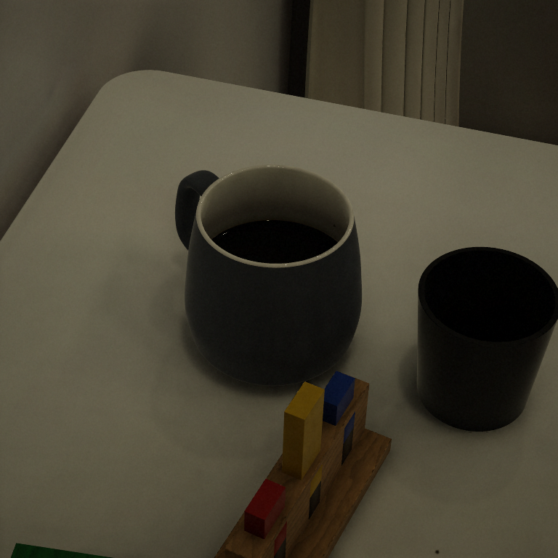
- Determine the physical width of the grey cup.
a. 9 centimeters
b. 17 centimeters
- a
- Guess how far the dark container is from the lens.
a. 35 centimeters
b. 277 centimeters
c. 139 centimeters
d. 69 centimeters
- d
- How far is the wooden block holder at (339, 450) from where the picture was taken?
a. 63 centimeters
b. 32 centimeters
- a
- Give the 3D distance separating the wooden block holder at (339, 450) and the dark container at (476, 294).
a. 44 centimeters
b. 29 centimeters
c. 12 centimeters
d. 19 centimeters
- c
